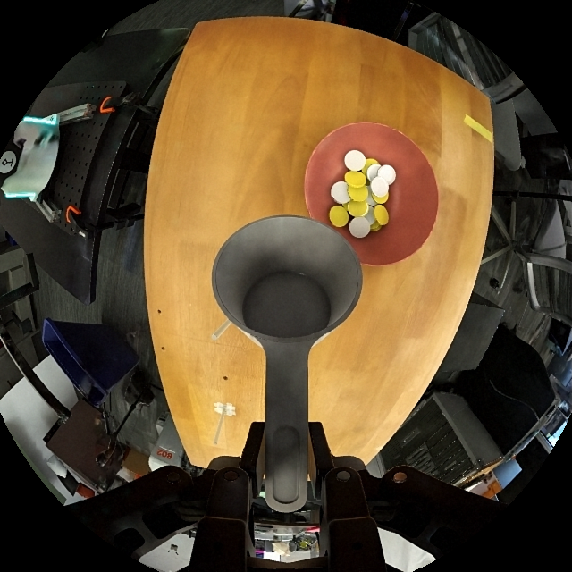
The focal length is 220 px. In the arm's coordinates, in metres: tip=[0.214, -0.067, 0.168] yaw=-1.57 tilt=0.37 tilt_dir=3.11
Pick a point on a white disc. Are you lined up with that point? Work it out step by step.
White disc: pixel (353, 158)
Going straight down, the gripper lands at: (287, 288)
Offset right in the picture ≈ 0.085 m
Offset up in the picture ≈ 0.185 m
Picture right, in the arm's axes = (cos(yaw), sin(yaw)) = (cos(-1.57), sin(-1.57)) = (0.001, -1.000)
Picture up, in the arm's axes = (-sin(yaw), cos(yaw)) = (1.000, 0.001)
Move = offset right * picture right + offset up * picture up = 0.085 * (0.001, -1.000) + 0.185 * (1.000, 0.001) = (0.185, -0.085) m
Goal = tip + move = (0.214, -0.067) + (0.185, -0.085) = (0.399, -0.152) m
Distance to move = sqrt(0.185^2 + (-0.085)^2) = 0.204 m
Lined up (within 0.02 m)? 0.204 >= 0.02, so no
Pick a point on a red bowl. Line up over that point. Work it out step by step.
Red bowl: pixel (416, 200)
Going straight down, the gripper lands at: (287, 288)
Offset right in the picture ≈ 0.175 m
Offset up in the picture ≈ 0.137 m
Picture right, in the arm's axes = (cos(yaw), sin(yaw)) = (cos(-1.57), sin(-1.57)) = (0.001, -1.000)
Picture up, in the arm's axes = (-sin(yaw), cos(yaw)) = (1.000, 0.001)
Move = offset right * picture right + offset up * picture up = 0.175 * (0.001, -1.000) + 0.137 * (1.000, 0.001) = (0.137, -0.175) m
Goal = tip + move = (0.214, -0.067) + (0.137, -0.175) = (0.351, -0.242) m
Distance to move = sqrt(0.137^2 + (-0.175)^2) = 0.222 m
Lined up to begin with (within 0.02 m)? 0.222 >= 0.02, so no
